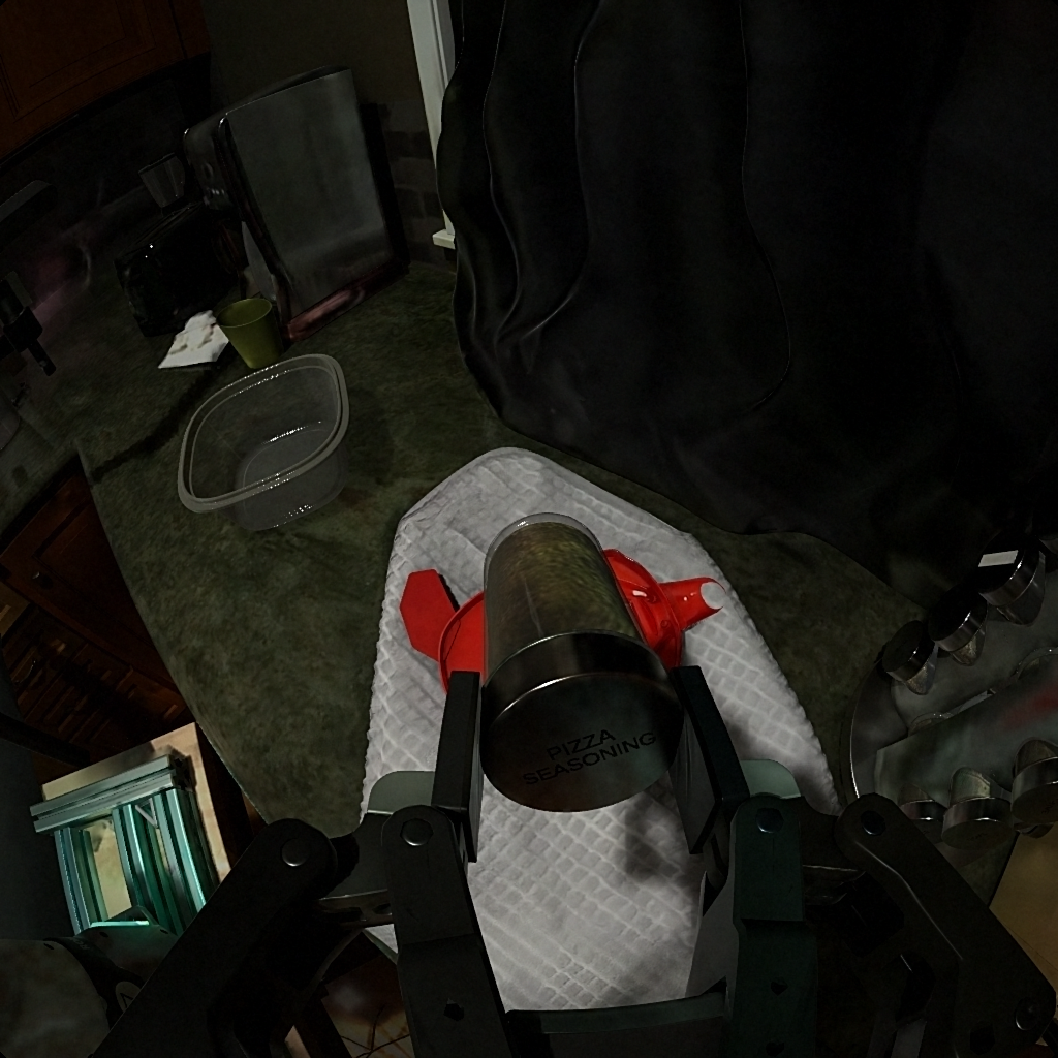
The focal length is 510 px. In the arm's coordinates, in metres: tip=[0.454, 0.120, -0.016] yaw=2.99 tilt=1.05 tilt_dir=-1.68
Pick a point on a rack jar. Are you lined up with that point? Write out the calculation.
Rack jar: at (1005, 559)
Where the gripper would land if it went straight down: (576, 711)
Gap right in the image ≈ 0.238 m
Gap up in the image ≈ 0.060 m
Image right, in the arm's axes = (cos(yaw), sin(yaw)) = (cos(2.99), sin(2.99)) = (-0.989, 0.151)
Image up, in the arm's axes = (-sin(yaw), cos(yaw)) = (-0.151, -0.989)
Move = gap right × image right + gap up × image up = 0.238 × (-0.989, 0.151) + 0.060 × (-0.151, -0.989) = (-0.244, -0.023) m
Goal = tip + move = (0.454, 0.120) + (-0.244, -0.023) = (0.210, 0.097) m
Length of the move = √((-0.244)² + (-0.023)²) = 0.245 m
Lined up (within 0.02 m)? 0.245 ≥ 0.02, so no
